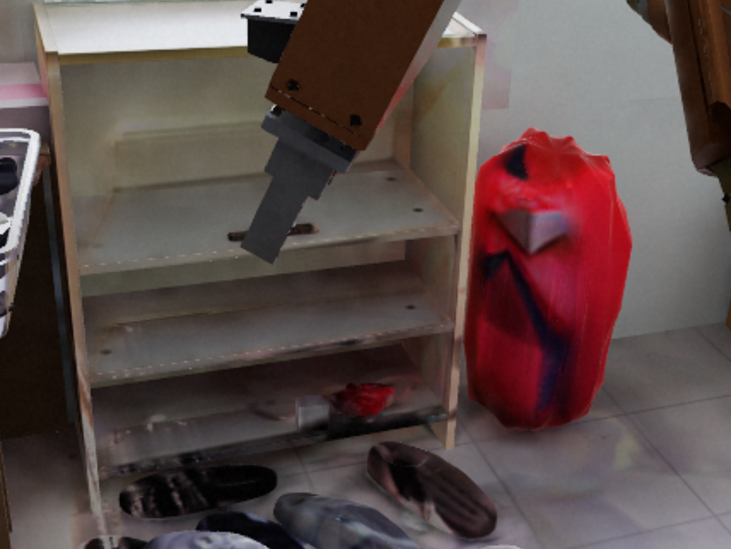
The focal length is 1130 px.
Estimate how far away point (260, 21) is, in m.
0.49
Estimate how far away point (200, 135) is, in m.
1.78
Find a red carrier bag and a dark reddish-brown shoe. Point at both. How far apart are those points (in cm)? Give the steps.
Red carrier bag: pixel (554, 248), depth: about 176.5 cm
Dark reddish-brown shoe: pixel (444, 498), depth: about 175.1 cm
Offset across the image: about 42.1 cm
Depth offset = 176.5 - 175.1 = 1.4 cm
Total distance = sqrt(offset across the image^2 + depth offset^2) = sqrt(42.1^2 + 1.4^2) = 42.1 cm
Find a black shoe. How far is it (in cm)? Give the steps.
Location: (140, 498)
Edges: (119, 504), (276, 473)
Apparent span = sqrt((276 - 119)^2 + (504 - 473)^2) = 160 px
True span: about 24.2 cm
Depth = focal length * true span / apparent span = 1130 * 24.2 / 160 = 170.9 cm
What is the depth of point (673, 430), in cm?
205.1
